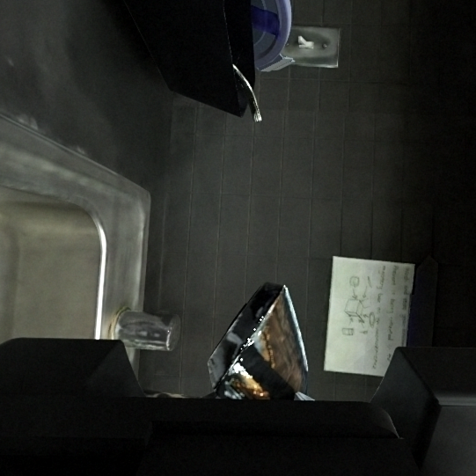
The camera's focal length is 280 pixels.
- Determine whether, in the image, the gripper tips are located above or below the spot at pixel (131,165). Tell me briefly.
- In the image, the gripper tips are below the spot at pixel (131,165).
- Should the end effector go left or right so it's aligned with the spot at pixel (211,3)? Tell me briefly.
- I'm going with left.
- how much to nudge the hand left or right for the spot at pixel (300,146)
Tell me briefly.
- From here, 6.1 centimetres right.
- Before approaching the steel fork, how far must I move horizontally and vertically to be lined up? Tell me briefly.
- 0.7 centimetres left and 14.8 centimetres up.
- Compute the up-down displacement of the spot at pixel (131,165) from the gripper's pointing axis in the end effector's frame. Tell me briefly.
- Should be 8.8 centimetres up.
